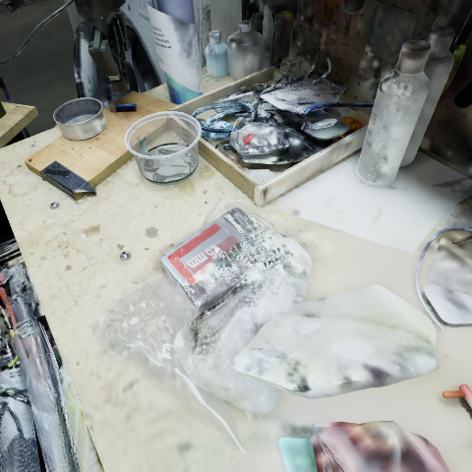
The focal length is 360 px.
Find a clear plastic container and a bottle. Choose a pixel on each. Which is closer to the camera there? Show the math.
Clear plastic container: at (166, 169), depth ≈ 53.6 cm
Bottle: at (390, 136), depth ≈ 45.5 cm
Compare the depths: 45.5 < 53.6
Answer: bottle
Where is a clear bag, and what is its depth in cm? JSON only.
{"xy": [196, 346], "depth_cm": 37.6}
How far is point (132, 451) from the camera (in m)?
0.336
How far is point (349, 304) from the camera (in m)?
0.401
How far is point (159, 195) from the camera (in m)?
0.557
